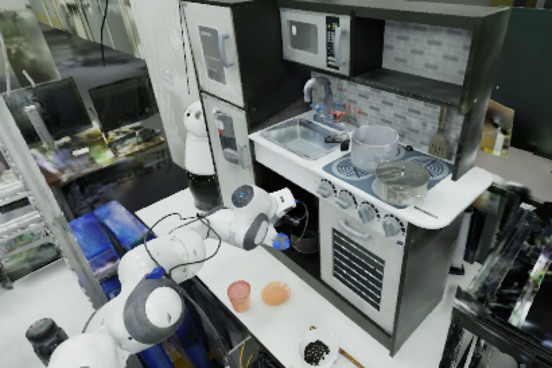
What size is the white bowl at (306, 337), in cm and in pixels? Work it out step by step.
Real size ≈ 12.0 cm
Opposite edges: (308, 367), (327, 331)
Apparent size = √((327 - 308)² + (367 - 331)²) = 41 px
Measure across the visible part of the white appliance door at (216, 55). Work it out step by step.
Real size ≈ 28.4 cm
Opposite edges: (206, 4), (225, 99)
Apparent size = √((225 - 206)² + (99 - 4)²) = 97 px
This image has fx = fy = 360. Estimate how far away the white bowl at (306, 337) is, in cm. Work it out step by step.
Depth = focal length · real size / apparent size = 360 · 12.0 / 41 = 105.4 cm
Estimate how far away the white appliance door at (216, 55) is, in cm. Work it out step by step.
Depth = focal length · real size / apparent size = 360 · 28.4 / 97 = 105.4 cm
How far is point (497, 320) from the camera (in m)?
0.600
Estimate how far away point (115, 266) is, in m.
1.176
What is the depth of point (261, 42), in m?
1.041
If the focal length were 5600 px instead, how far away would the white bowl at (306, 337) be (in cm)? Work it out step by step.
Depth = focal length · real size / apparent size = 5600 · 12.0 / 41 = 1639.0 cm
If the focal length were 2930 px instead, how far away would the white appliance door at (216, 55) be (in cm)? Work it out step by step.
Depth = focal length · real size / apparent size = 2930 · 28.4 / 97 = 857.9 cm
